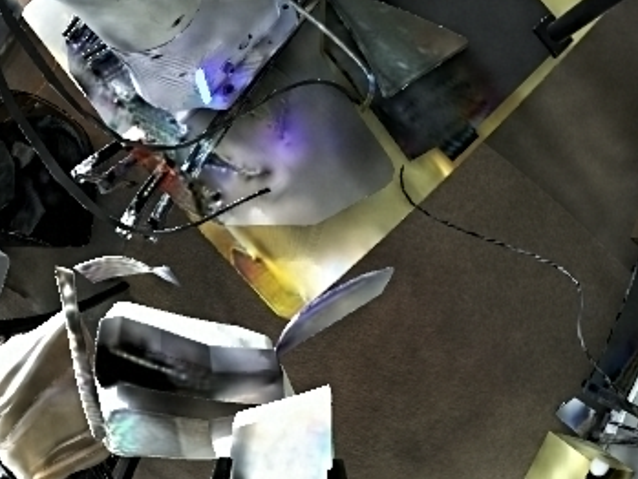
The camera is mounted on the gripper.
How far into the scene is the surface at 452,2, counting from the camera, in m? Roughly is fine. About 0.52 m.
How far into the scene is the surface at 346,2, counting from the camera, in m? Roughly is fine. About 0.50 m.
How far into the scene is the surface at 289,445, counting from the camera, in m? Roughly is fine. About 0.13 m.
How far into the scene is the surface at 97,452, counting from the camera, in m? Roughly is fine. About 0.47 m.
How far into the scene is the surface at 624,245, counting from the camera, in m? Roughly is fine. About 1.36 m.
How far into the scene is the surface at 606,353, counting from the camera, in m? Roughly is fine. About 1.32 m.
